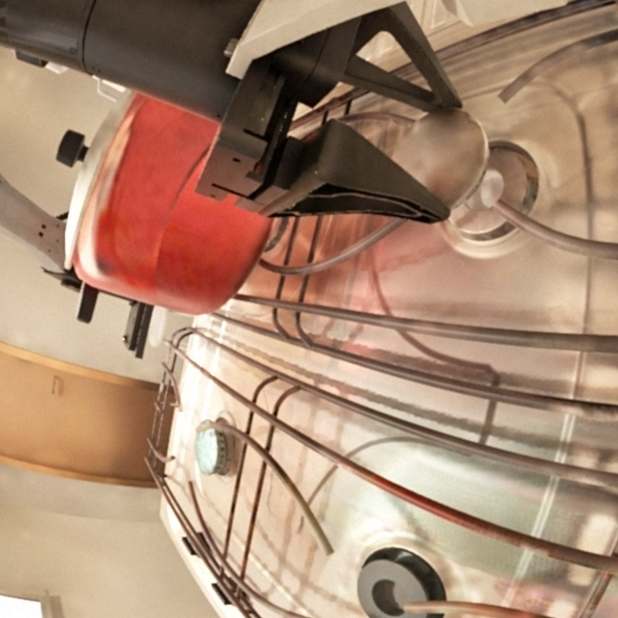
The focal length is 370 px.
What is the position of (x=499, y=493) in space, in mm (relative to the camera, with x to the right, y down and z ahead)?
(84, 91, 143)

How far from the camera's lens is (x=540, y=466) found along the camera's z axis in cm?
11.4

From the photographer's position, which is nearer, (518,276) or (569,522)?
(569,522)

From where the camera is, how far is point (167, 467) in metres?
0.45

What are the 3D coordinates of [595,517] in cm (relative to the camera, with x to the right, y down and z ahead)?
(11.1, 9.4, 10.4)

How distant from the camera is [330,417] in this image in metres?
0.24

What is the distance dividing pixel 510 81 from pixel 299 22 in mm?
179

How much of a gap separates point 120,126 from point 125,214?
0.06m

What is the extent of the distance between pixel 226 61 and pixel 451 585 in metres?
0.24

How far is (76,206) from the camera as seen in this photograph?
20.6 cm

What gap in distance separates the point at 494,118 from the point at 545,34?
72mm

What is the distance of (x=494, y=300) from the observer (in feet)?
0.55

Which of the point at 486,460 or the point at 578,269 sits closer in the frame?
the point at 578,269

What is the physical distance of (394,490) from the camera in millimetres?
142

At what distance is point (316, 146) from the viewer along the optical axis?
0.10m

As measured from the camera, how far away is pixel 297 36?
0.234 feet
